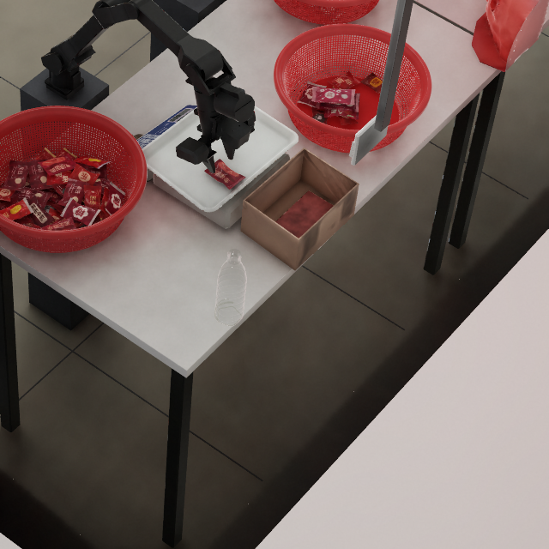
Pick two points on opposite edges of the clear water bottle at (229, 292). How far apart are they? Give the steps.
Physical size ≈ 5.7 cm
Opposite edges: (216, 291), (245, 294)
Size in the image = sqrt((245 - 216)^2 + (294 - 291)^2) = 29 px
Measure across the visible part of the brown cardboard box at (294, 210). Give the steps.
Physical size ≈ 23.2 cm
Opposite edges: (259, 244), (338, 169)
Size in the image = sqrt((338 - 259)^2 + (244 - 169)^2) = 109 px
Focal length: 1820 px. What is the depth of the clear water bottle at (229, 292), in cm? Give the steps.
Depth = focal length * physical size / size in the image = 1820 * 5.7 / 29 = 357.7 cm
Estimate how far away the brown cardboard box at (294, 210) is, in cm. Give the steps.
Depth = focal length * physical size / size in the image = 1820 * 23.2 / 109 = 387.4 cm
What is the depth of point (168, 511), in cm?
409.6
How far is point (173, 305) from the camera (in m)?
3.683
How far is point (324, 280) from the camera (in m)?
4.750
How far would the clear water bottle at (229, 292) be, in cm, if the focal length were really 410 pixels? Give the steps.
Depth = focal length * physical size / size in the image = 410 * 5.7 / 29 = 80.6 cm
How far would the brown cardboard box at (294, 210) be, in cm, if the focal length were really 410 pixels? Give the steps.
Depth = focal length * physical size / size in the image = 410 * 23.2 / 109 = 87.3 cm
